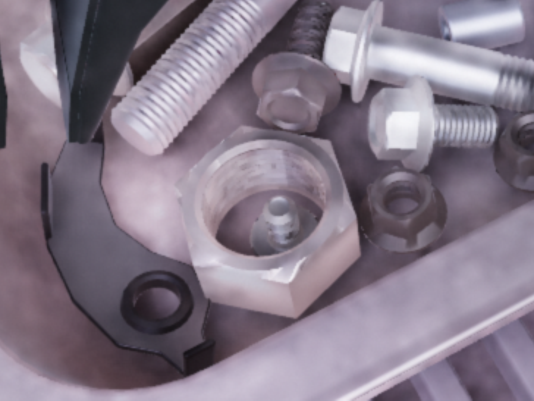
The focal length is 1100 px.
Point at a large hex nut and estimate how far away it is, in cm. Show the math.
Location: (255, 168)
Opposite edges: (246, 126), (294, 318)
Apparent span = sqrt((294 - 246)^2 + (318 - 126)^2) = 198 px
Physical span: about 3.0 cm
Depth = focal length * physical span / apparent span = 1100 * 3.0 / 198 = 16.7 cm
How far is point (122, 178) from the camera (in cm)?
18.2
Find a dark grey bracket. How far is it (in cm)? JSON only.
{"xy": [88, 275], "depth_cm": 16.7}
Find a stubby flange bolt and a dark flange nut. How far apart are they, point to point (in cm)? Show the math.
Stubby flange bolt: pixel (393, 119), depth: about 16.9 cm
Dark flange nut: pixel (402, 181), depth: about 17.2 cm
Offset in the image plane: about 1.0 cm
Depth offset = 17.2 - 16.9 = 0.3 cm
Straight-line distance = sqrt(offset in the image plane^2 + depth offset^2) = sqrt(1.0^2 + 0.3^2) = 1.0 cm
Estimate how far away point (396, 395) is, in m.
0.18
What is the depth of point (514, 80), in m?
0.18
